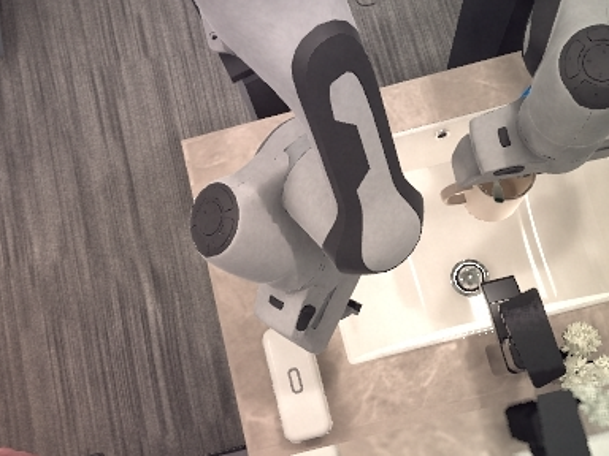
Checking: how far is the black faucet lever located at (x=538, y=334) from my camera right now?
about 863 mm

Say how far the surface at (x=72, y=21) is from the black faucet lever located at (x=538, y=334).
about 1714 mm

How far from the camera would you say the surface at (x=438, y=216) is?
about 1215 mm

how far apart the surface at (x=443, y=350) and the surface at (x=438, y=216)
about 267 mm

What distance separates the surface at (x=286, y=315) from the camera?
about 784 mm

